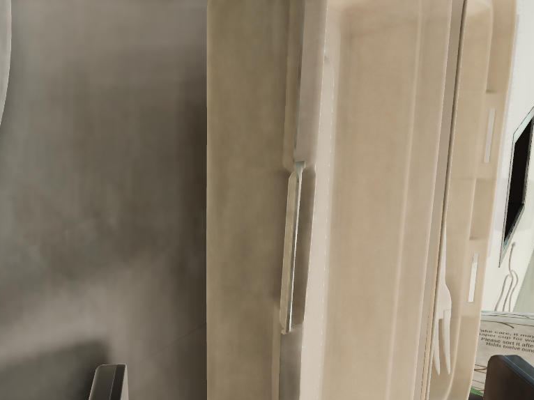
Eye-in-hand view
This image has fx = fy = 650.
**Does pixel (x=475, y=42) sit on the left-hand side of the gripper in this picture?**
no

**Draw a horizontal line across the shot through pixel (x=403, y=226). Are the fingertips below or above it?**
The fingertips appear below pixel (x=403, y=226) in the shot.

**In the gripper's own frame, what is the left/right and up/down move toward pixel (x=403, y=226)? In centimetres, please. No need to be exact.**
Go 5cm right and 2cm up.

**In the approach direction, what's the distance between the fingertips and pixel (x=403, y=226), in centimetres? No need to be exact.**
Still 8cm.

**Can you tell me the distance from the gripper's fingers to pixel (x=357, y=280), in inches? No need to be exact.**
About 4in.

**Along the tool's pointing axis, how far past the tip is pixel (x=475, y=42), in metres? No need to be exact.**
About 0.22m.

